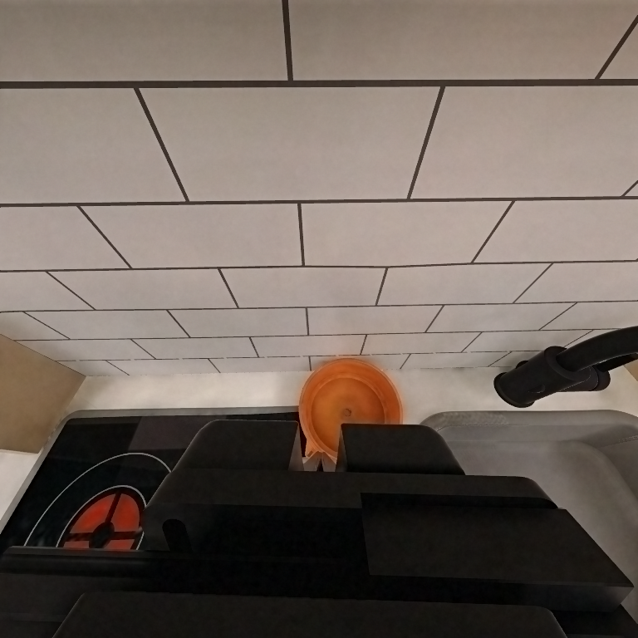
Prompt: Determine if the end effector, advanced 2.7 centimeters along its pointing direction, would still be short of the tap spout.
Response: Yes.

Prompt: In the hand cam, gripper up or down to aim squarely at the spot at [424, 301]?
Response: up

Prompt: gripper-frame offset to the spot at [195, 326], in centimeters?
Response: left by 9.7, up by 6.6, forward by 5.7

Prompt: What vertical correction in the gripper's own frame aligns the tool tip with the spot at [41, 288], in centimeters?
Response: up by 10.0

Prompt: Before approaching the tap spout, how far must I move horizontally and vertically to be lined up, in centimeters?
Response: right by 19.2, up by 5.8

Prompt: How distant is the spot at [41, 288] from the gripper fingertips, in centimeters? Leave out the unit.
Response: 20.1

